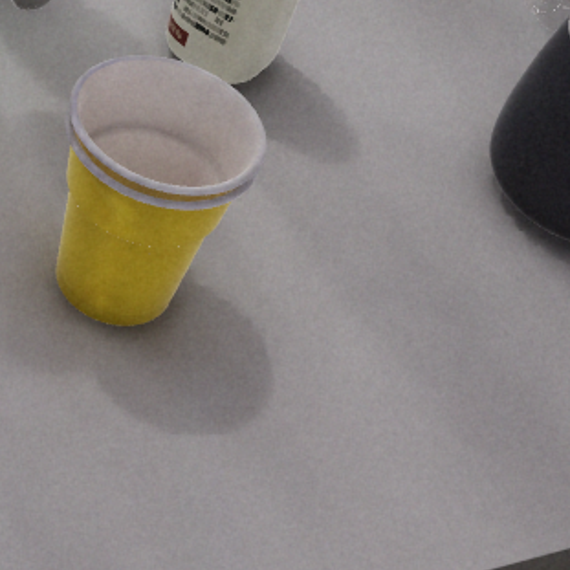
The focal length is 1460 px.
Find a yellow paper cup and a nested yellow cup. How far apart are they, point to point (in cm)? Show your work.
Yellow paper cup: pixel (121, 264), depth ≈ 54.5 cm
Nested yellow cup: pixel (206, 156), depth ≈ 56.8 cm
Offset in the image plane ≈ 5.2 cm
Depth offset = 56.8 - 54.5 = 2.3 cm
Total distance = sqrt(offset in the image plane^2 + depth offset^2) = sqrt(5.2^2 + 2.3^2) = 5.7 cm
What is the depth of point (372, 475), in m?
0.550
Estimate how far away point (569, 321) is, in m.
0.638
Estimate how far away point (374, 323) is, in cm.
60.8
